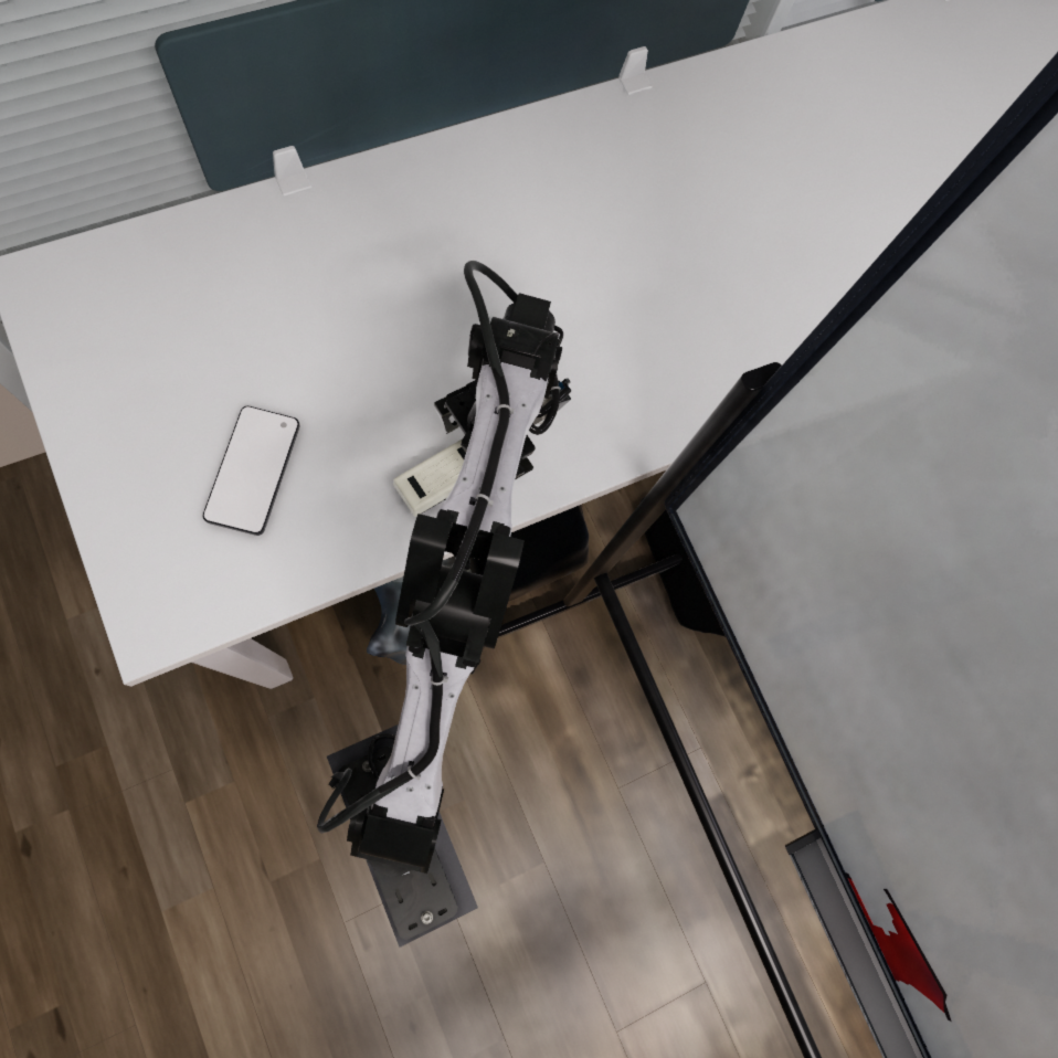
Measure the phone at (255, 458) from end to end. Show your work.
True span: about 15.9 cm
Endpoints: (231, 528), (271, 412)
Span in the image = sqrt((271 - 231)^2 + (528 - 412)^2) = 123 px
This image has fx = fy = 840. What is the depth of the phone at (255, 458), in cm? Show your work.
Distance from the camera = focal length * true span / span in the image = 840 * 15.9 / 123 = 108.6 cm
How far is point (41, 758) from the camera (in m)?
1.64
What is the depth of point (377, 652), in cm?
146.6
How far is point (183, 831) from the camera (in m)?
1.63
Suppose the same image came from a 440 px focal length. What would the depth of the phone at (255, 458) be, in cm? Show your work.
Distance from the camera = focal length * true span / span in the image = 440 * 15.9 / 123 = 56.9 cm
